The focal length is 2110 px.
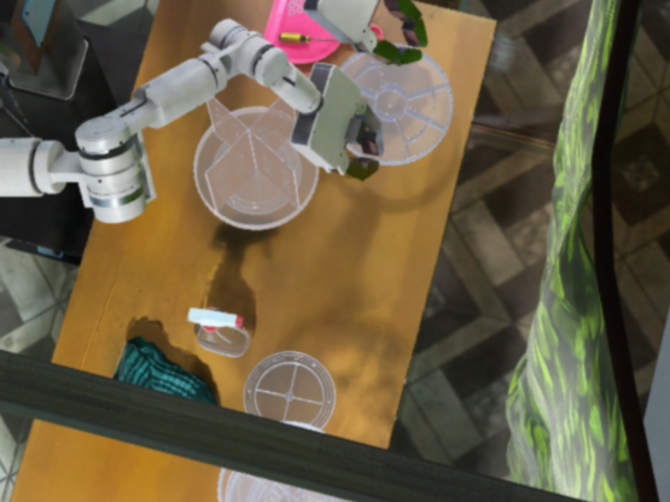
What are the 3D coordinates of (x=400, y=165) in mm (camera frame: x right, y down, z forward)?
(121, -158, 3933)

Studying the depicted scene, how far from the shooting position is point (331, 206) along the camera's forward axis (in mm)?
3917

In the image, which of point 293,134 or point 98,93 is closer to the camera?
point 293,134

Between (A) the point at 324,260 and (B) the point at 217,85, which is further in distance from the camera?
(A) the point at 324,260

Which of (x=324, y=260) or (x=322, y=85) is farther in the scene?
(x=324, y=260)

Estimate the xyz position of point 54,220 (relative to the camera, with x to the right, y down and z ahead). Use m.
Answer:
(-0.612, -0.067, 4.615)

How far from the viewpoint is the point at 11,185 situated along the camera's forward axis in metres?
3.347

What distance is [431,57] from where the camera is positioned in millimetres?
3979

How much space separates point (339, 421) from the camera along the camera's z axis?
382.6cm

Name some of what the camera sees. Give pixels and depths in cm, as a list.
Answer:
- clear plastic container [263,169]: 386.0 cm

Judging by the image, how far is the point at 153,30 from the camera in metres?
4.001

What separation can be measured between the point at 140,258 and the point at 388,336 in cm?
47.9

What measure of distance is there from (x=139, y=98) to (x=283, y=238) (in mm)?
622

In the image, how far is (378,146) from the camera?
3827 mm

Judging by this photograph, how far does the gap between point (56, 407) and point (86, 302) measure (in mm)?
1946

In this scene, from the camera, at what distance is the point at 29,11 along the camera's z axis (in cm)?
354.8

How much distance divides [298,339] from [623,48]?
4.571 feet

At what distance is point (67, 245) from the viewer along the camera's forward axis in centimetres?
460.1
